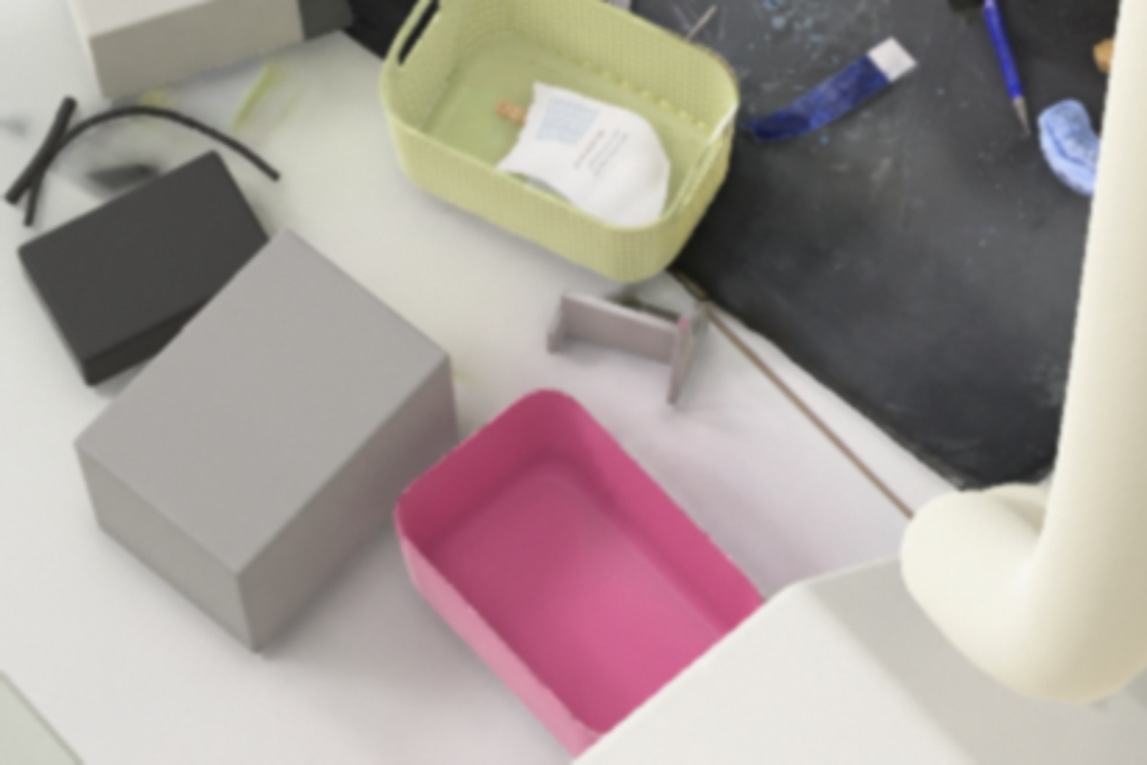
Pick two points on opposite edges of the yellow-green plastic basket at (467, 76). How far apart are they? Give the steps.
Actual span ≈ 13.2 cm
Edge pixels: (503, 228), (608, 2)
Span in pixels = sqrt((608 - 503)^2 + (228 - 2)^2) = 249 px
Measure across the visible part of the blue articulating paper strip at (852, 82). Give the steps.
Actual span ≈ 9.9 cm
Edge pixels: (756, 139), (906, 52)
Span in pixels = sqrt((906 - 756)^2 + (139 - 52)^2) = 173 px
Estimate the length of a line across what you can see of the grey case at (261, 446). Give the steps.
Actual span ≈ 18.5 cm
Edge pixels: (148, 566), (391, 310)
Span in pixels = sqrt((391 - 148)^2 + (566 - 310)^2) = 353 px
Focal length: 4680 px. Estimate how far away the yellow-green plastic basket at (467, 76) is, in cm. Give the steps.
Depth = focal length * actual span / span in pixels = 4680 * 13.2 / 249 = 248.1 cm
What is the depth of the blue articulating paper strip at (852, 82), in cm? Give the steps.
Depth = focal length * actual span / span in pixels = 4680 * 9.9 / 173 = 267.8 cm
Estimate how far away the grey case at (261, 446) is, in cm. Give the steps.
Depth = focal length * actual span / span in pixels = 4680 * 18.5 / 353 = 245.3 cm
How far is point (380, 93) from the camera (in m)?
2.453
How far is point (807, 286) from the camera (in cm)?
249.6
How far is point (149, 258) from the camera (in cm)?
246.7
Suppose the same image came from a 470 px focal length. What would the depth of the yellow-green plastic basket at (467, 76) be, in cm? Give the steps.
Depth = focal length * actual span / span in pixels = 470 * 13.2 / 249 = 24.9 cm
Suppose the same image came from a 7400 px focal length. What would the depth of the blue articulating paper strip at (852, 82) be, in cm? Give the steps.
Depth = focal length * actual span / span in pixels = 7400 * 9.9 / 173 = 423.5 cm
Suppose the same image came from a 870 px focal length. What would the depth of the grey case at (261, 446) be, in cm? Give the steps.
Depth = focal length * actual span / span in pixels = 870 * 18.5 / 353 = 45.6 cm
